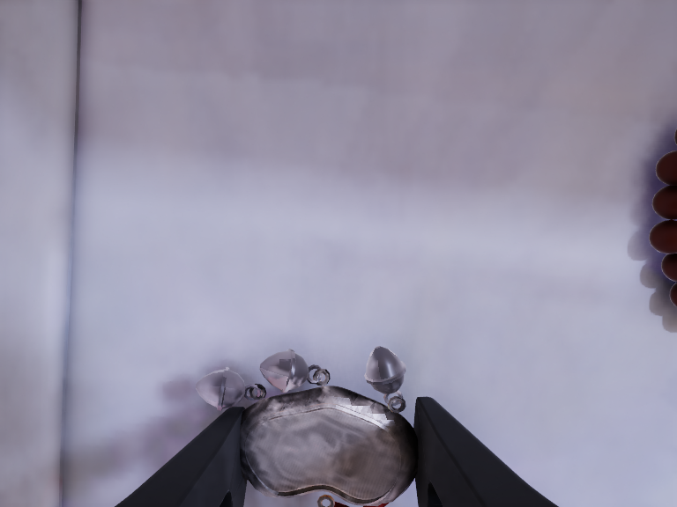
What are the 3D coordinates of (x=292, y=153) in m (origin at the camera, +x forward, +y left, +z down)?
(0.105, 0.011, -0.024)

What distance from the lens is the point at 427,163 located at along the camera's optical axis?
4.17 inches

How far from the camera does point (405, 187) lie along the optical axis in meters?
0.11

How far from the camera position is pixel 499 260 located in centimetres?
11.0

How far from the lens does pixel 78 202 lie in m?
0.11

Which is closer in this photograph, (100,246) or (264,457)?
(264,457)

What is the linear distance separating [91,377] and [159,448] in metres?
0.03

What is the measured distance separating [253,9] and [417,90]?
41 mm

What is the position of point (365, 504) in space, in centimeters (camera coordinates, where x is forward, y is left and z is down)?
(8.2, -0.5, 4.6)

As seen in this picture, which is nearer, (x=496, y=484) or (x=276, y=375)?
(x=496, y=484)

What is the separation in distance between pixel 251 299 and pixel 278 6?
0.224 ft

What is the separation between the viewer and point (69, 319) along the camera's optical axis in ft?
0.37

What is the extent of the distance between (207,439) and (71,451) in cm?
7.3

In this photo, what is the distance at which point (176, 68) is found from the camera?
0.334 ft

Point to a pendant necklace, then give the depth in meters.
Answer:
(340, 446), 0.081 meters

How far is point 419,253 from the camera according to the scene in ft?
0.36

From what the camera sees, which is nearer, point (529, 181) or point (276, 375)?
point (276, 375)

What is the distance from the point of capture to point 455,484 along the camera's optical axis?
59 mm
